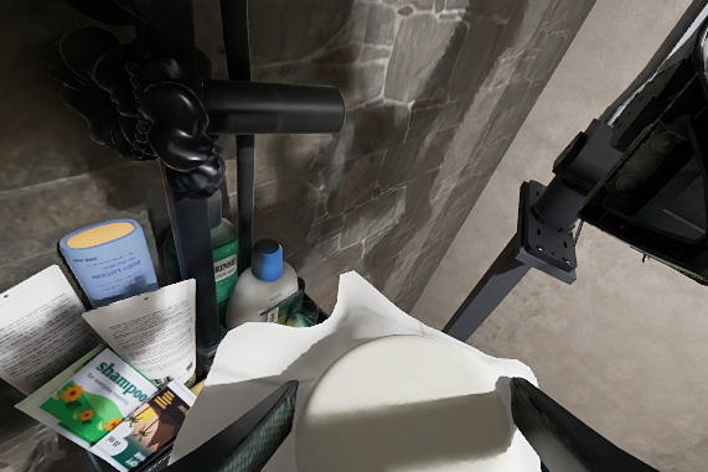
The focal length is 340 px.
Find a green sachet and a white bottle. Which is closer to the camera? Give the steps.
Green sachet: pixel (102, 397), depth ~ 30.2 cm
White bottle: pixel (256, 294), depth ~ 39.9 cm
Compare the depths: 30.2 < 39.9
Closer: green sachet
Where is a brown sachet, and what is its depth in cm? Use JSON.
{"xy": [120, 444], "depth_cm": 32.0}
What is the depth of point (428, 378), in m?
0.091
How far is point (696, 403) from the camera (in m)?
1.243
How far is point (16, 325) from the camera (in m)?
0.256
